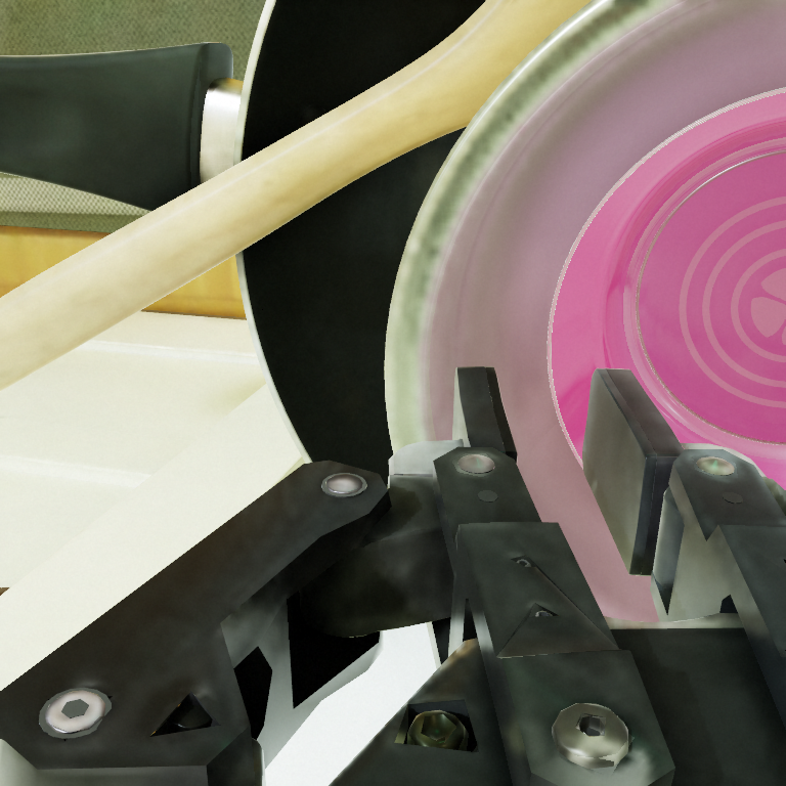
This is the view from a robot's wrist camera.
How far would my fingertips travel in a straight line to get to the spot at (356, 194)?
119 millimetres
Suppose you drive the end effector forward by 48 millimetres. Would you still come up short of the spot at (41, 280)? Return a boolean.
true
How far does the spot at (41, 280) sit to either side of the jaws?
left: 120 millimetres
